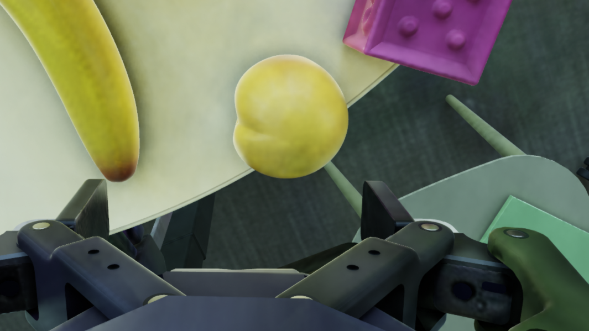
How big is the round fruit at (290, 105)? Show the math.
Physical span ≈ 6.1 cm
Edge pixels: (288, 178), (293, 54)
Span in the image = √((293 − 288)² + (178 − 54)²) = 124 px
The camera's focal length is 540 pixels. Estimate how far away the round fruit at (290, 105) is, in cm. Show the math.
Distance from the camera = focal length × physical span ÷ span in the image = 540 × 6.1 ÷ 124 = 26.6 cm
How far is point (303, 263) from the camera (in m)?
0.382
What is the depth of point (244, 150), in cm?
26.6
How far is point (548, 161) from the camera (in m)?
0.978
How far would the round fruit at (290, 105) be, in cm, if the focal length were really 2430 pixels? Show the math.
Distance from the camera = focal length × physical span ÷ span in the image = 2430 × 6.1 ÷ 124 = 119.5 cm
